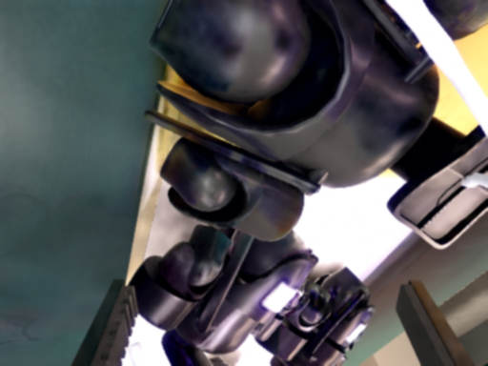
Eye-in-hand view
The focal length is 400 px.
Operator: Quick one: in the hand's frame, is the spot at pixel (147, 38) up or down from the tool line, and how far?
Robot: It's 6.0 cm up.
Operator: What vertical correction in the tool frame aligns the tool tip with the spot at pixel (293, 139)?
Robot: It's 1.7 cm up.
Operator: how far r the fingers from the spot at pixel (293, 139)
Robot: My estimate: 10.4 cm.
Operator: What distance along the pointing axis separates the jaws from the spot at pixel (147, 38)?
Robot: Still 16.9 cm.
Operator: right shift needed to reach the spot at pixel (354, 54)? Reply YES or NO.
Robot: YES
